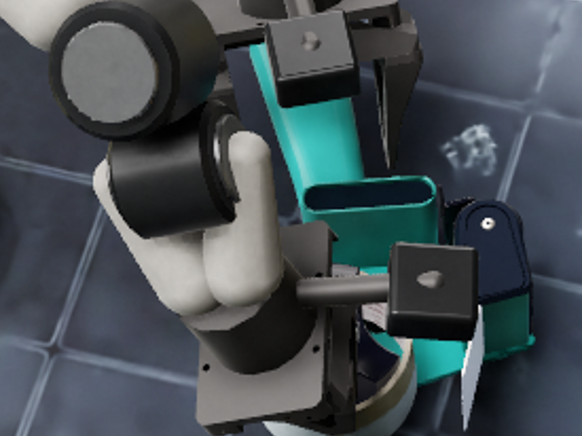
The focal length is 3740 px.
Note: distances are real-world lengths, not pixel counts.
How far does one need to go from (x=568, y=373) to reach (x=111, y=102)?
1.201 feet

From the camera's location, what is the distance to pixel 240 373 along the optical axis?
1.777 meters

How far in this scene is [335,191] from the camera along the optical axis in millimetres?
1921

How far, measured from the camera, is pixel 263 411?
5.779ft

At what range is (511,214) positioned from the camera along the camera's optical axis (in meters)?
1.900

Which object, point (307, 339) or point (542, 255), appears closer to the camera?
point (307, 339)

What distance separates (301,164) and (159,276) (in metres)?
0.228

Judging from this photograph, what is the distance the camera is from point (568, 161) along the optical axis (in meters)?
1.992

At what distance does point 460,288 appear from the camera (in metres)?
1.745

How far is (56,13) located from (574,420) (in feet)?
1.299

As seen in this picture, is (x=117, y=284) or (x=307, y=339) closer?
(x=307, y=339)

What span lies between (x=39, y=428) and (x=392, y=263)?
26.5 centimetres

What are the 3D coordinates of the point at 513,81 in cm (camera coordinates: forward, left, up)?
(202.1, -12.0, 7.4)

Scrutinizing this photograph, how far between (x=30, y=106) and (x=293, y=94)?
25.4 cm

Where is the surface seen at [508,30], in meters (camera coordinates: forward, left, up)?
(2.039, -0.119, 0.102)

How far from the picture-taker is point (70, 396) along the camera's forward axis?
1.936 meters

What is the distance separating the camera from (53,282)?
1.972m

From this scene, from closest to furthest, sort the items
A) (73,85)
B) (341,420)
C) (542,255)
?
(73,85), (341,420), (542,255)

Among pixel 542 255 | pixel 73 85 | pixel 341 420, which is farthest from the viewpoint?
pixel 542 255

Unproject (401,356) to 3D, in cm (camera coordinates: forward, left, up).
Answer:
(193.3, -5.7, -7.2)

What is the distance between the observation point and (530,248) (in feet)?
6.451

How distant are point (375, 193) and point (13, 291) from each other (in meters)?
0.203
